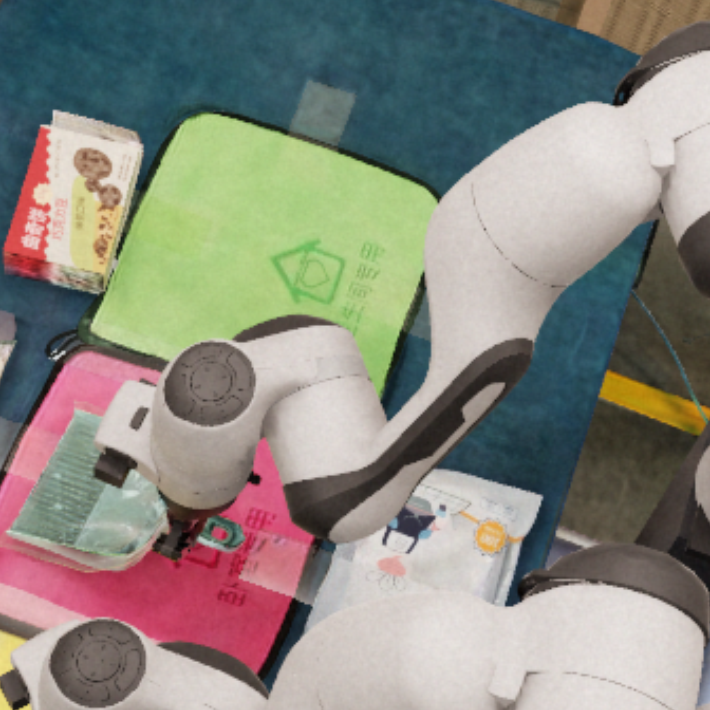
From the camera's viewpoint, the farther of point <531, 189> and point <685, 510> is point <685, 510>.
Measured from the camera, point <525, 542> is 2.12 m away.
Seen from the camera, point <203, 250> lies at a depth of 2.22 m.
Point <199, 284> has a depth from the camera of 2.20 m.
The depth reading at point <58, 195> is 2.18 m.
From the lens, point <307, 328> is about 1.77 m away.
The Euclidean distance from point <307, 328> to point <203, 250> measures 0.46 m.
